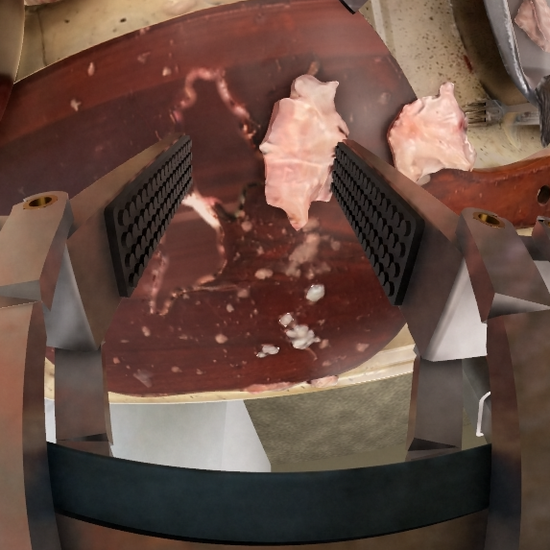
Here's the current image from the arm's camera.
The range offset of the spot at pixel (x=237, y=451) beyond the metal fork at (x=495, y=107) is 45.4 inches.
The range offset of the spot at pixel (x=151, y=374) beyond the spot at pixel (x=72, y=77) is 5.1 inches.
The range offset of the spot at pixel (x=352, y=249) beyond the spot at pixel (x=341, y=152) is 4.1 inches.
The range offset of the spot at pixel (x=312, y=213) beyond the pink fish chunk at (x=413, y=138) is 1.4 inches.
Along the camera's viewing axis, the spot at pixel (x=57, y=49) is 6.0 inches out.
From the spot at pixel (x=341, y=152) to the pink fish chunk at (x=413, y=138) it is 3.2 inches.
